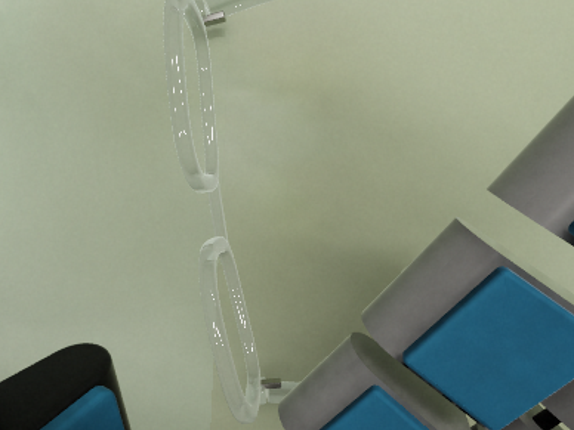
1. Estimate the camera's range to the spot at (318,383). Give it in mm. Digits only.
86
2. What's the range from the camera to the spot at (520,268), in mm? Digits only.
69
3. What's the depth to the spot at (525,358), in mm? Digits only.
69
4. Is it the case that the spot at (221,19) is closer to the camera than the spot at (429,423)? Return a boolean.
False
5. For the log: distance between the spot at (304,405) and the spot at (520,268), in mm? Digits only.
48
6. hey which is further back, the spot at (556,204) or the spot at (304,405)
spot at (304,405)
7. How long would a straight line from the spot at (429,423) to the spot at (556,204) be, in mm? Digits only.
45
